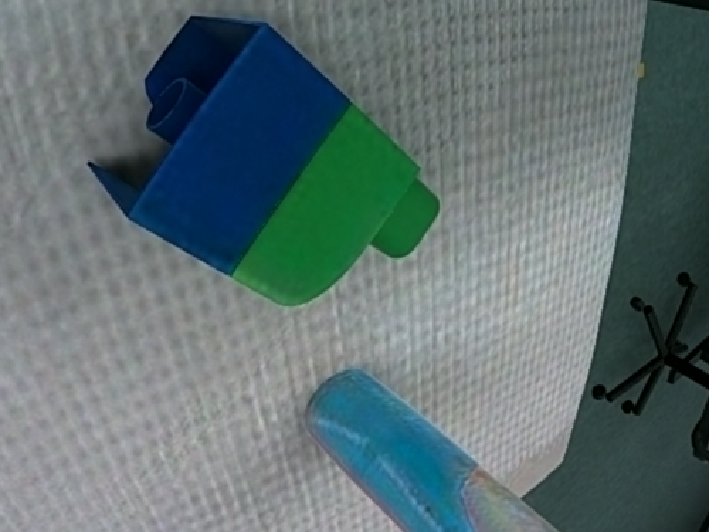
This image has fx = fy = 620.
pixel [495, 386] depth value: 15.8 inches
the toy block at [271, 97] distance from viewpoint: 6.6 inches
pixel [514, 13] camera distance: 11.0 inches
more distant: pixel [321, 13] or pixel [443, 392]: Pixel [443, 392]
